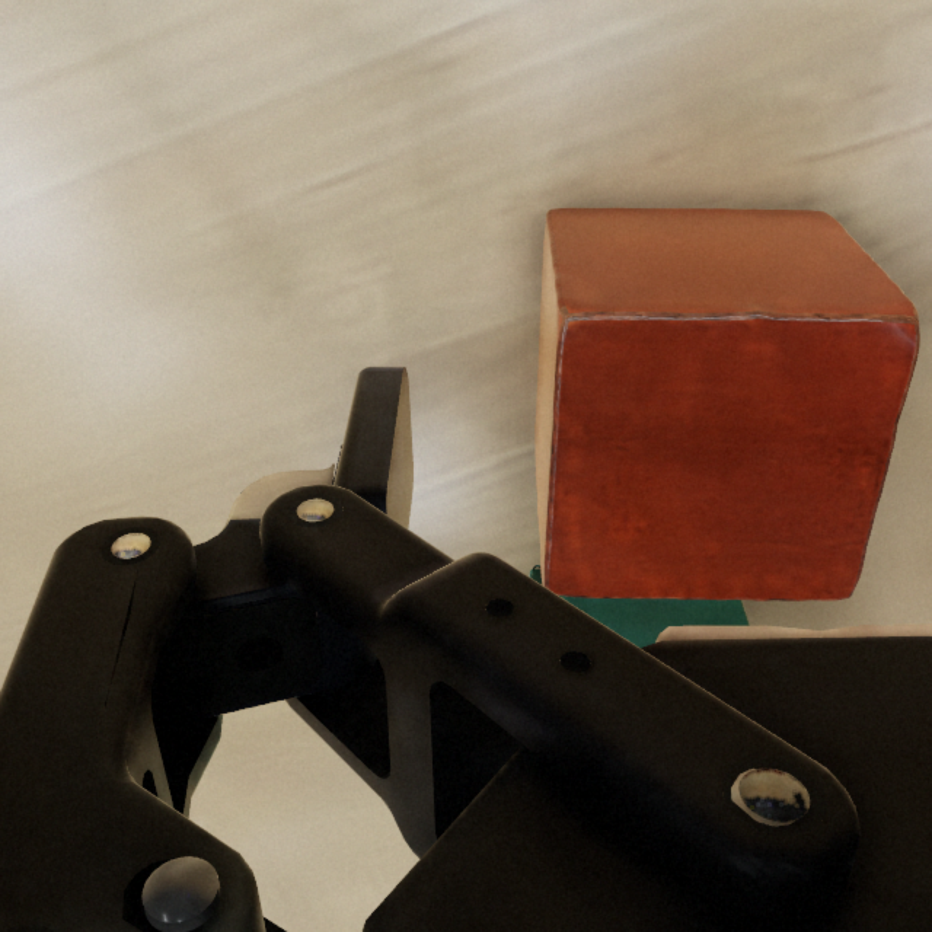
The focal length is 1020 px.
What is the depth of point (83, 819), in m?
0.073
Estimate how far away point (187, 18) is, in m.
0.168
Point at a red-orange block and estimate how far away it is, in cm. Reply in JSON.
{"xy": [736, 414], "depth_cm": 14.6}
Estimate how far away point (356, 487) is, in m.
0.118
